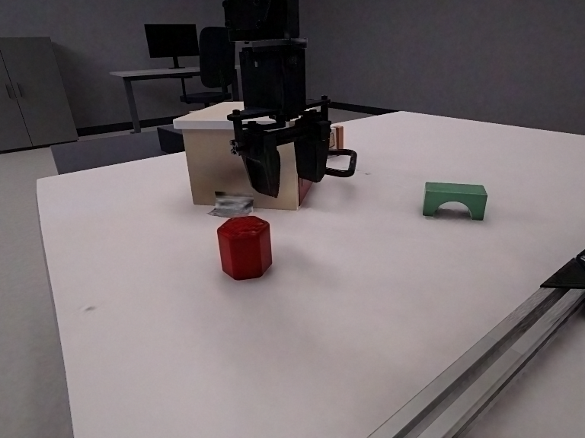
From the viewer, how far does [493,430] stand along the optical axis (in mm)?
178

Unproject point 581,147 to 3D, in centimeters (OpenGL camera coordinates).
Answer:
(49.5, 12.2, -62.5)

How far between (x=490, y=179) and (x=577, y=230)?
0.510 ft

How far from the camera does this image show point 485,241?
0.346m

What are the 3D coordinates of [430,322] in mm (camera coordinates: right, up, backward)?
(94, -71, -248)

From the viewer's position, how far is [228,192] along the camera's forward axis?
43.5 centimetres

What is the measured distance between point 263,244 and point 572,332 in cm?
22.0

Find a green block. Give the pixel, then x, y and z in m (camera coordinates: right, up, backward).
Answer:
(473, 198), at (0.188, 0.021, -0.379)

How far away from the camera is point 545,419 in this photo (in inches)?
7.17

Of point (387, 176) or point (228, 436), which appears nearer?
point (228, 436)

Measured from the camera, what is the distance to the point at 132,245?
0.366 m

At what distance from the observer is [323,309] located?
265mm

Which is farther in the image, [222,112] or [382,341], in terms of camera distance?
[222,112]

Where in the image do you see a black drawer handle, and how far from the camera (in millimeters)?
[352,171], 419 millimeters

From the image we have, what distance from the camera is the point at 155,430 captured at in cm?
18.4

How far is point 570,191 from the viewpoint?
45.1 centimetres

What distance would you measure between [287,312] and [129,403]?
0.112 meters

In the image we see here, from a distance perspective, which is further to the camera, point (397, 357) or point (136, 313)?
point (136, 313)

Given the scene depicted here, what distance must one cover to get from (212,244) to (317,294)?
13.0cm

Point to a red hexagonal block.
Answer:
(252,254)
